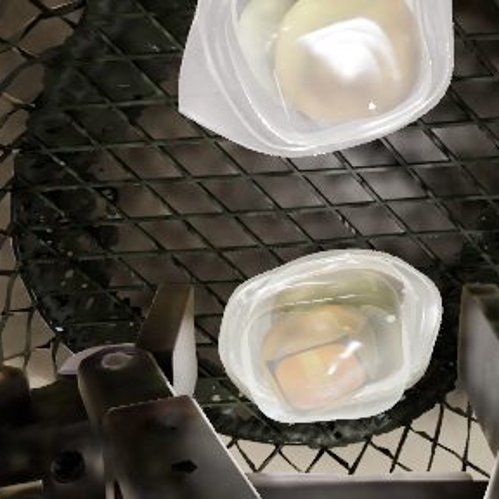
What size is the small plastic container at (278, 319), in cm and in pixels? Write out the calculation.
True size: about 4.6 cm
Opposite edges: (218, 336), (436, 336)
Size in pixels = 436 - 218 = 218 px
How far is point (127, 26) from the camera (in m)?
0.15
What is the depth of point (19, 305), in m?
0.18
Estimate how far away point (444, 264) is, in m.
0.17
